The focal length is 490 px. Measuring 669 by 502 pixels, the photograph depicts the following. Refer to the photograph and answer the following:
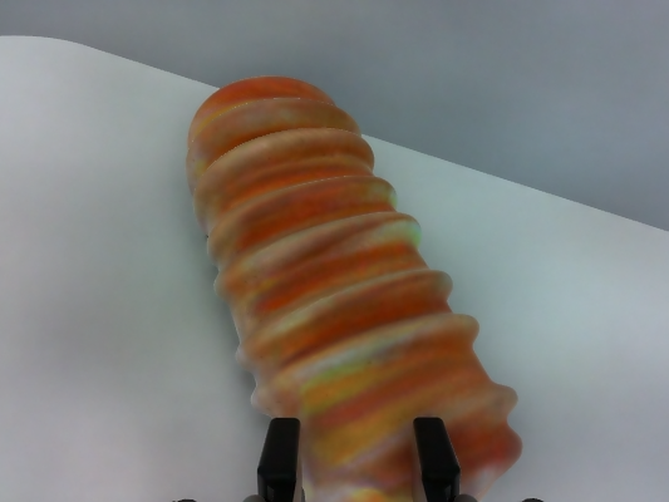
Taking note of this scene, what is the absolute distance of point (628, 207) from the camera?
0.226 meters

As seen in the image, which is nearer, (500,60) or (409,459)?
(409,459)

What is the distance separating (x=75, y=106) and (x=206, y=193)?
0.279 ft

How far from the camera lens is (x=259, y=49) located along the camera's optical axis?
0.199 m

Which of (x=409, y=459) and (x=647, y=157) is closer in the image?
(x=409, y=459)

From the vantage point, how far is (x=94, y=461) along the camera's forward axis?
132 millimetres

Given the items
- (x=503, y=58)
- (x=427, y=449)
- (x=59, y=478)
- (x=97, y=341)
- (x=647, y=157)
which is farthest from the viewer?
(x=647, y=157)

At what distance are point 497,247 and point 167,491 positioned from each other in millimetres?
147

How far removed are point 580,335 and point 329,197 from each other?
116mm

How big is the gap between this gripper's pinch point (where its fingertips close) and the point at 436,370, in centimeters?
2.9

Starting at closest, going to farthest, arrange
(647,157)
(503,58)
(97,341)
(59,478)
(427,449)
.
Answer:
(427,449) < (59,478) < (97,341) < (503,58) < (647,157)

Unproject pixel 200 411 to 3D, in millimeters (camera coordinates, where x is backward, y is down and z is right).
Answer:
(-144, 46, -39)

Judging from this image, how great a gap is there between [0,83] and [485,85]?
0.187 metres

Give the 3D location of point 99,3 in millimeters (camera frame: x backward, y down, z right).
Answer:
(-197, -98, -93)

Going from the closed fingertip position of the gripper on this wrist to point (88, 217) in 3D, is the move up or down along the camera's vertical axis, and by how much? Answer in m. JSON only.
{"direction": "up", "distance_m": 0.059}

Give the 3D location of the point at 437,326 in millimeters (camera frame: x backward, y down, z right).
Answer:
(-127, 20, 27)

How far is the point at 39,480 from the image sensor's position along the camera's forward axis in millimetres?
127

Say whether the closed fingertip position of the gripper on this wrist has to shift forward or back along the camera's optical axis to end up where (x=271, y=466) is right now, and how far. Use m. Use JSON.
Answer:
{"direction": "back", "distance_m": 0.017}

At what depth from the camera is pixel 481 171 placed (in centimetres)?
22.6

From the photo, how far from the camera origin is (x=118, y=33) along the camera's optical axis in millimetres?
206

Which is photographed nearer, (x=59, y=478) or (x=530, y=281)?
(x=59, y=478)

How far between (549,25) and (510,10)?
0.015 meters

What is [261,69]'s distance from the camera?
0.677 ft

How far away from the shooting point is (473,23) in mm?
173

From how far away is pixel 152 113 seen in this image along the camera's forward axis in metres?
0.201

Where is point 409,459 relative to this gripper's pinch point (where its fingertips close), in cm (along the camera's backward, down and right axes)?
(-0.1, 0.1, 1.2)

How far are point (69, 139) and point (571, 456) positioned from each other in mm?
208
